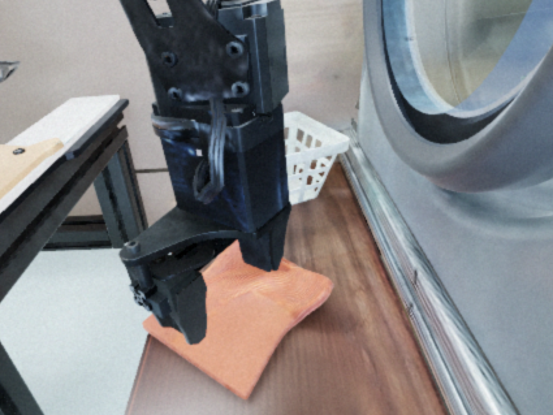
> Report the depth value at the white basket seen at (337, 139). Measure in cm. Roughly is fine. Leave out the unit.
37
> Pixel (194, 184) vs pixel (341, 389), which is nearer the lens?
pixel (194, 184)
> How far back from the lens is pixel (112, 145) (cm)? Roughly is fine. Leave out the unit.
39
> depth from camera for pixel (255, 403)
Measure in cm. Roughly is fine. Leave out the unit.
21
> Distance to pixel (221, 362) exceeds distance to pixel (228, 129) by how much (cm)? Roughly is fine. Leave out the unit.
10
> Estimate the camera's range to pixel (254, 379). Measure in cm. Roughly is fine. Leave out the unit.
22
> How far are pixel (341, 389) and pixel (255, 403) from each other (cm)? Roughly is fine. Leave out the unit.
5
